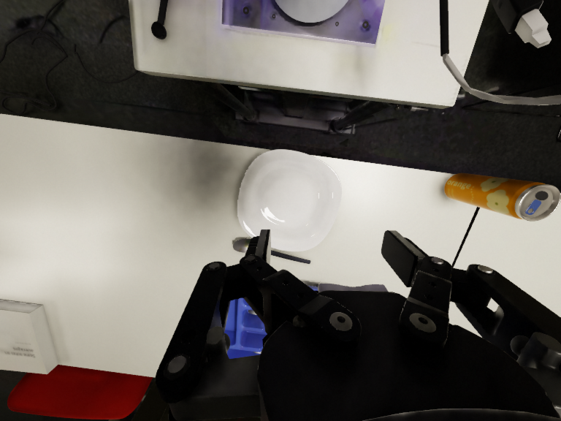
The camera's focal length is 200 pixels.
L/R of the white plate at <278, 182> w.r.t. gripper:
Left.
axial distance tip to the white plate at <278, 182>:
28.1cm.
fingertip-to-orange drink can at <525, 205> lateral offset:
Right by 32.3cm.
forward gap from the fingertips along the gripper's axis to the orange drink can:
14.2cm.
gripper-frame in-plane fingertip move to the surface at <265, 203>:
Left by 7.9cm; down by 6.7cm.
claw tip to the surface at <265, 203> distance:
29.7cm.
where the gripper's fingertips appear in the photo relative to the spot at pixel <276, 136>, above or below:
Below.
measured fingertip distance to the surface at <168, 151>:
41.4cm.
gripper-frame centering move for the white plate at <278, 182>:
Left by 4.9cm; down by 1.8cm.
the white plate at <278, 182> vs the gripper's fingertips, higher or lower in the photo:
Higher.
